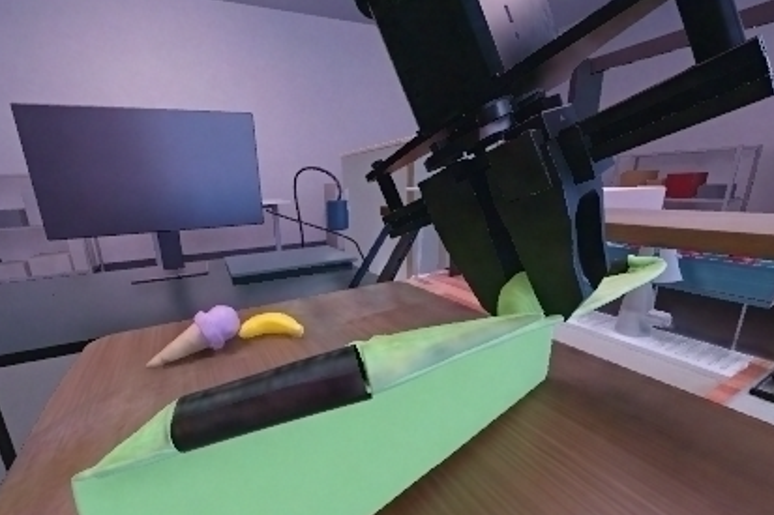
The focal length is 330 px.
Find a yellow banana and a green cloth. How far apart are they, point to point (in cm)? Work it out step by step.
Yellow banana: at (265, 323), depth ≈ 36.3 cm
Green cloth: at (372, 407), depth ≈ 14.1 cm
Difference across the image ≈ 10.0 cm
Depth difference = 36.3 - 14.1 = 22.2 cm
Total distance = sqrt(difference across the image^2 + depth difference^2) = sqrt(10.0^2 + 22.2^2) = 24.3 cm
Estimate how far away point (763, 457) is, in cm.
18.8
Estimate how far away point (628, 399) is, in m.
0.24
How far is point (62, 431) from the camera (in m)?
0.23
